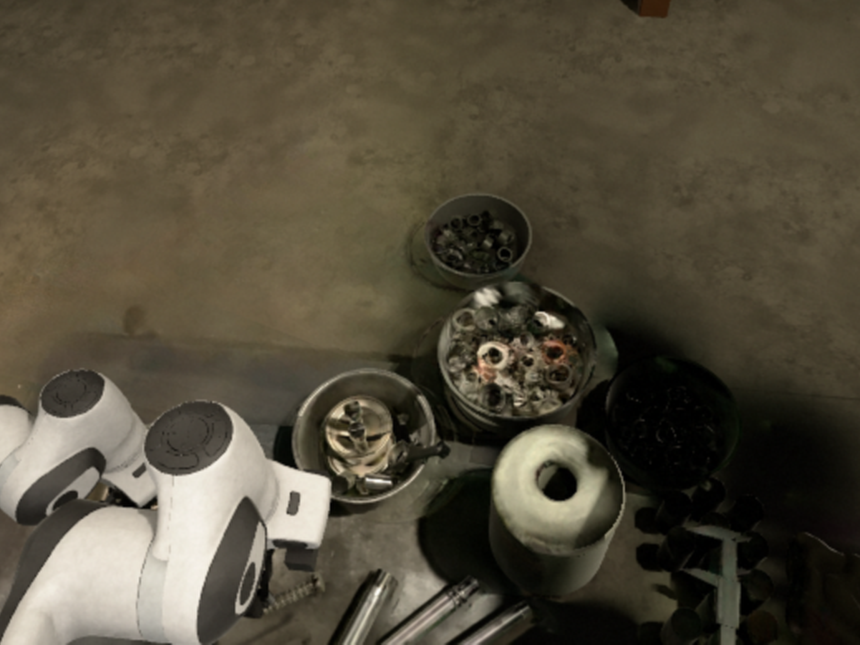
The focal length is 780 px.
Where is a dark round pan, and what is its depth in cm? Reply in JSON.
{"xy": [690, 370], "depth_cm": 128.4}
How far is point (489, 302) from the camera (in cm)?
139.1
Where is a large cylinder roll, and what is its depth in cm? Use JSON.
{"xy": [557, 498], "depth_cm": 112.4}
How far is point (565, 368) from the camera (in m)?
1.255
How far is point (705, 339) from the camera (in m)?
1.396
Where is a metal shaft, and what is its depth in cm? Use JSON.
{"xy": [418, 624], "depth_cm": 110.2}
